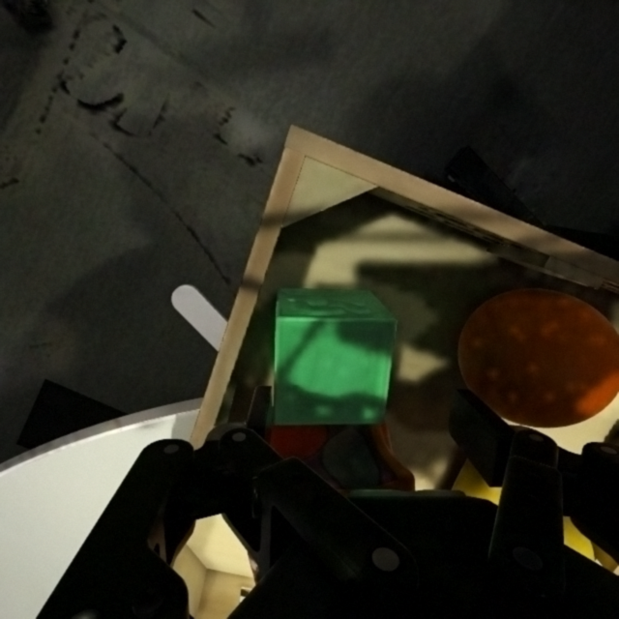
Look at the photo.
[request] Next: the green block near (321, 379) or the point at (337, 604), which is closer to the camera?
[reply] That would be the point at (337, 604).
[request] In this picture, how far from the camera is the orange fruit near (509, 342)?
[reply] It's 0.167 m away.
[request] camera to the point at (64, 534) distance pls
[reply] I'd estimate 0.254 m.
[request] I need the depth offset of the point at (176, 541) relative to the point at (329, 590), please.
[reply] By about 0.034 m.
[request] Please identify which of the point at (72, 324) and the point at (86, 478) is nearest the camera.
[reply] The point at (86, 478), I think.
